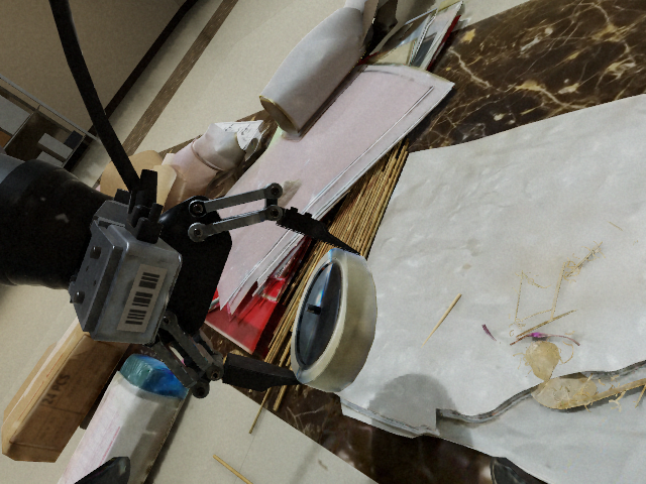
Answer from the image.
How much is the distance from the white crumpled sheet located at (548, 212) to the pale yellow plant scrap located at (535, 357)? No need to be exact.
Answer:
about 0.13 m
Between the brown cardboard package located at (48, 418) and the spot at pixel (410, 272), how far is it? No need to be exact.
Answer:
about 0.55 m
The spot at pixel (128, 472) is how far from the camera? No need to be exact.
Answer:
about 0.09 m
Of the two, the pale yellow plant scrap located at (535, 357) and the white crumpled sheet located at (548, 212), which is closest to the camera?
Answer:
the pale yellow plant scrap
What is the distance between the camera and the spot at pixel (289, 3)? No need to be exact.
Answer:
about 1.41 m
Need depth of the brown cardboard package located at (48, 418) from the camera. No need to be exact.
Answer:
about 0.54 m
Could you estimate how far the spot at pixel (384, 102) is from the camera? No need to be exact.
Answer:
about 0.57 m
